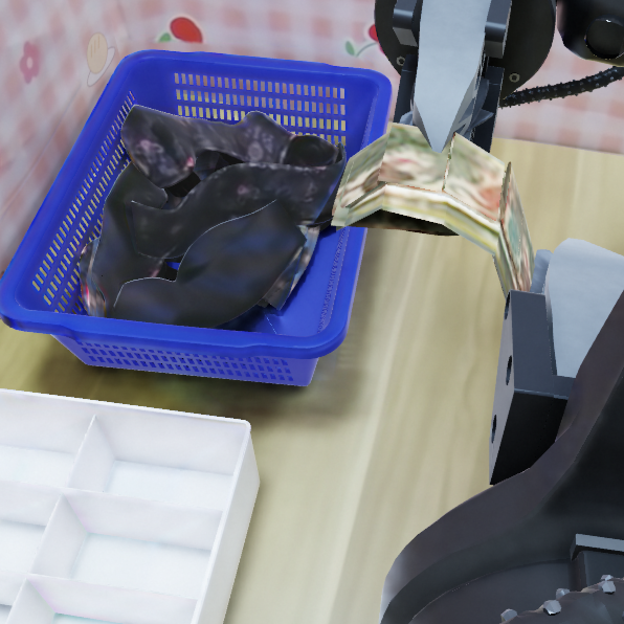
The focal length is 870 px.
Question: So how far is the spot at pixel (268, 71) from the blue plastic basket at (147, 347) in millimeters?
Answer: About 342 mm

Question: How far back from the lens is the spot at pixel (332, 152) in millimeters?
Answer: About 845 mm

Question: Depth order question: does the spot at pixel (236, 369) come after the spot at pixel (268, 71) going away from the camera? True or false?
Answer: False

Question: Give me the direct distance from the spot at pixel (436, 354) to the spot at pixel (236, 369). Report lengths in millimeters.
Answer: About 174 mm

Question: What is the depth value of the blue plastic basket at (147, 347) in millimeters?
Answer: About 655 mm

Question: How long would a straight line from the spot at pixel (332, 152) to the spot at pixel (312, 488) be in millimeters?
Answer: About 336 mm

